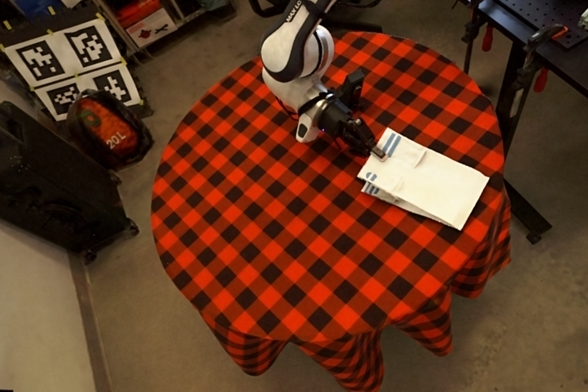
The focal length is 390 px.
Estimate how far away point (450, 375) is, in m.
1.406
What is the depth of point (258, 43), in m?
2.364
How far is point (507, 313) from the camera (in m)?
1.442
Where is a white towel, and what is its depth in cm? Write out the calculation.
Pixel: (439, 199)
Opposite edges: (369, 156), (473, 206)
Span in the image = √((473 - 369)² + (206 - 156)²) = 115 px
Actual span ≈ 24.9 cm
Depth = focal length × actual span / span in the image = 390 × 24.9 / 115 = 84.4 cm
